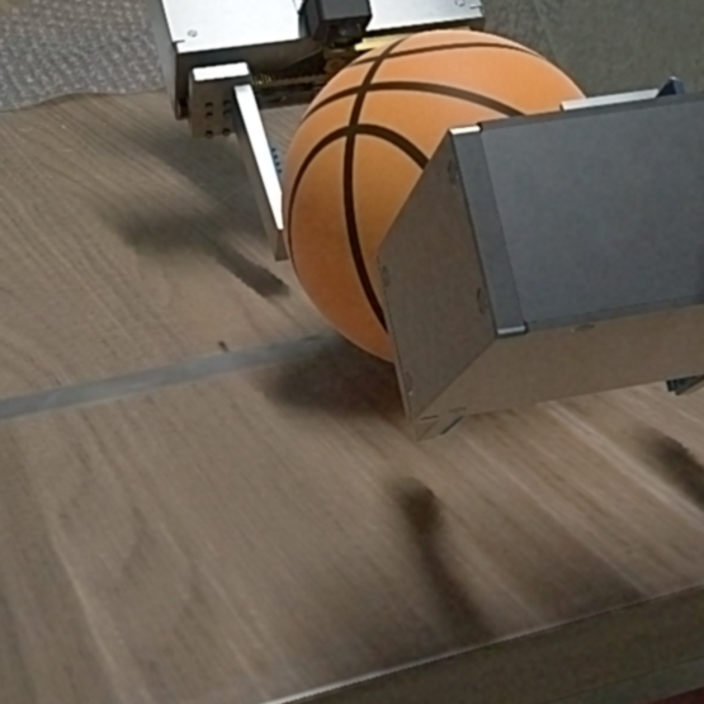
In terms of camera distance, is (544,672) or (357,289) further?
(357,289)

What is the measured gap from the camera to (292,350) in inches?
23.38

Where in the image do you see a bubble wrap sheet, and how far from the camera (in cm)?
(9, 75), 113.0 cm

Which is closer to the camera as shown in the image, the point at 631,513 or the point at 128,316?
the point at 631,513

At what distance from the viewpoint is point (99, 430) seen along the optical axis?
53.6cm

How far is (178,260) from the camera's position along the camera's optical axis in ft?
2.322

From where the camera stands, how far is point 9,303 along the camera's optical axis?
0.669 meters

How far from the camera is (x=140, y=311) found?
2.125 feet

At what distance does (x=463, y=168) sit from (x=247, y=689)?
0.154m

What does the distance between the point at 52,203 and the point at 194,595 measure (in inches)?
16.87

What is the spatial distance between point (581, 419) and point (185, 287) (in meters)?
0.222

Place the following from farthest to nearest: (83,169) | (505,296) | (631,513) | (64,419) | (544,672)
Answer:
1. (83,169)
2. (64,419)
3. (631,513)
4. (544,672)
5. (505,296)

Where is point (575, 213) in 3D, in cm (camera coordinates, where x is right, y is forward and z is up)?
(4.4, 30.2, 2.7)

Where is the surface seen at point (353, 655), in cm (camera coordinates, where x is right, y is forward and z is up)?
(0.0, 39.3, -7.9)

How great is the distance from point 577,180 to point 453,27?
414 mm

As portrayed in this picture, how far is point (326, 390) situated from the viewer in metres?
0.556

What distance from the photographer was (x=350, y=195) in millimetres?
504

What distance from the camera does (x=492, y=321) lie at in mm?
294
